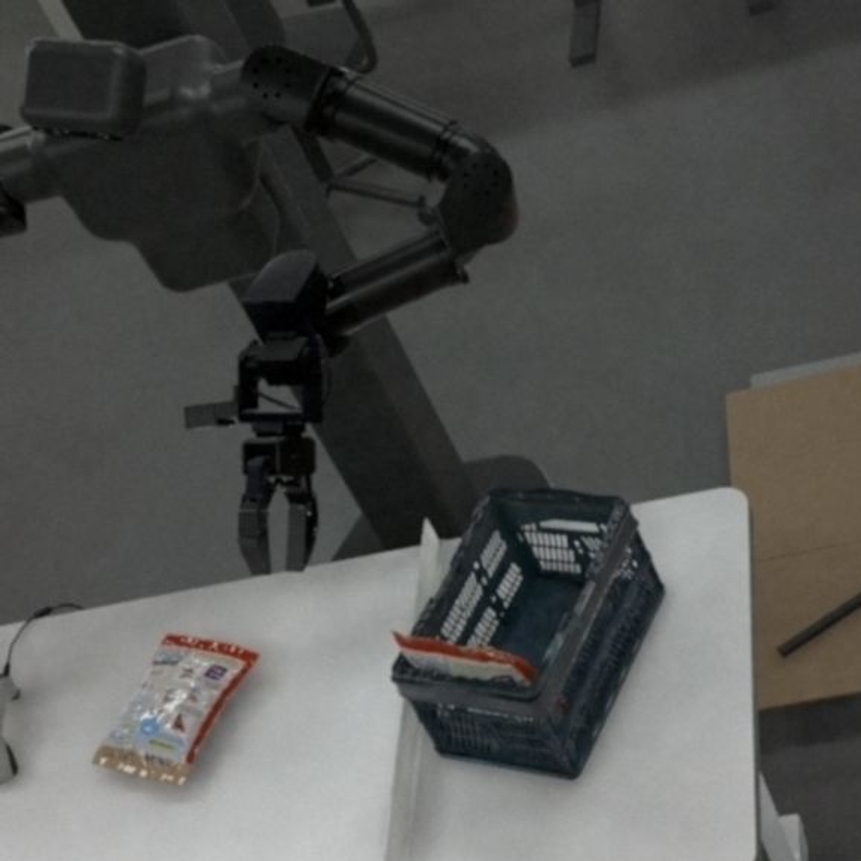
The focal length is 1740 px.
What's the overall length of the dark blue-grey crate located at (605, 631), in meters?
=> 0.36 m
Camera distance of the dark blue-grey crate located at (605, 631), in meters?
=> 2.07 m
Guess how far the snack bag located at (455, 660) is from the lens. Use meters.
=> 1.97 m
What's the 3D distance the snack bag located at (455, 660) to the white divider strip located at (396, 836), in meters?
=> 0.23 m
Can you tell how far the white divider strip located at (396, 836) is from the camera, in meters?
=> 2.03 m
